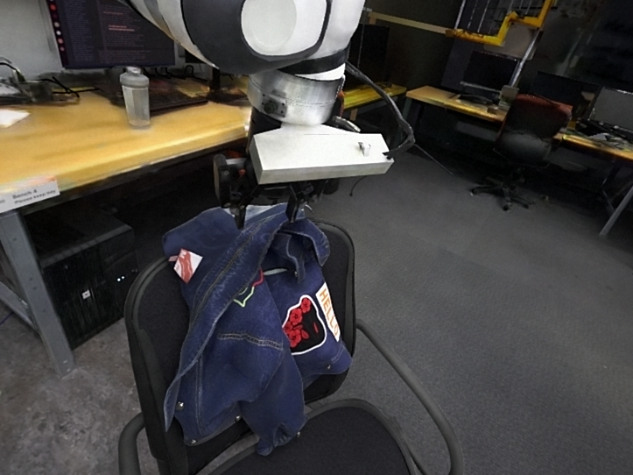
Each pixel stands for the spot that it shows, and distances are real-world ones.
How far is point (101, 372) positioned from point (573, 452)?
1909mm

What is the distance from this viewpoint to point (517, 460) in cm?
131.0

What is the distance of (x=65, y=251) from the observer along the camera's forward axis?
125.5 cm

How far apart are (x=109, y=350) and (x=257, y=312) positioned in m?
1.20

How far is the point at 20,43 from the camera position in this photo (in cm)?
155.6

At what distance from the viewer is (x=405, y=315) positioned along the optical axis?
5.996ft

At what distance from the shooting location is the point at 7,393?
51.76 inches

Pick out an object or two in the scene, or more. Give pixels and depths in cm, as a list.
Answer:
- jean jacket (256,365): 58.3 cm
- shaker (131,89): 136.8 cm

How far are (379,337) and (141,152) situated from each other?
1.07 m

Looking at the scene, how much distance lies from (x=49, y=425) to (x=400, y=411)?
124.4cm

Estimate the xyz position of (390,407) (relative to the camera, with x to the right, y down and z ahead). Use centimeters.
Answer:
(31.3, 69.3, 142.1)

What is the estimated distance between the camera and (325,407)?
90.9cm

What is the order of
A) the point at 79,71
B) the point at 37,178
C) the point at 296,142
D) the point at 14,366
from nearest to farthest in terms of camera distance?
the point at 296,142
the point at 37,178
the point at 14,366
the point at 79,71

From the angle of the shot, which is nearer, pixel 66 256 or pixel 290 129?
pixel 290 129

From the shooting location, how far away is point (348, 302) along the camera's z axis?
2.712 ft

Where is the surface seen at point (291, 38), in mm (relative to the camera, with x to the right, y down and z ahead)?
(-16, -134, 215)

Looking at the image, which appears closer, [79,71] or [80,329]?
[80,329]

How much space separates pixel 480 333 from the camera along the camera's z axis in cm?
179.5
